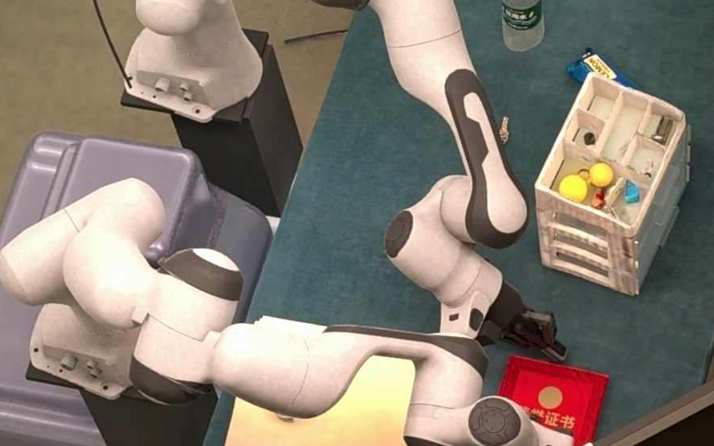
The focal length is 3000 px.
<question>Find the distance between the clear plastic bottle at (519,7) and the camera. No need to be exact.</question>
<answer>The distance from the camera to the clear plastic bottle at (519,7) is 15 ft.</answer>
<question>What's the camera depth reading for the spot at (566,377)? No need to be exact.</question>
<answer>Judging by eye, the spot at (566,377) is 15 ft from the camera.</answer>
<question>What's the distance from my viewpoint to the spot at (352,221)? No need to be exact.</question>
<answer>Judging by eye, the spot at (352,221) is 15 ft from the camera.</answer>
